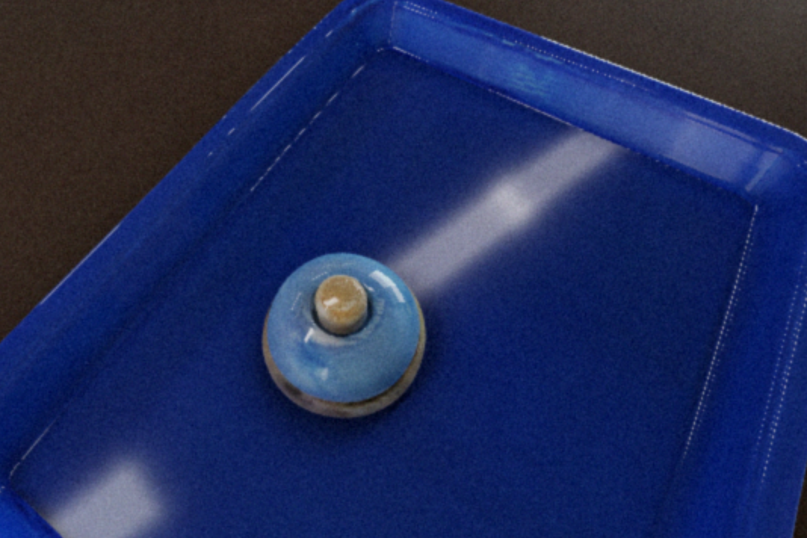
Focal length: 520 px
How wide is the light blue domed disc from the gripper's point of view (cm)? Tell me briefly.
The span of the light blue domed disc from edge to edge is 6.4 centimetres.
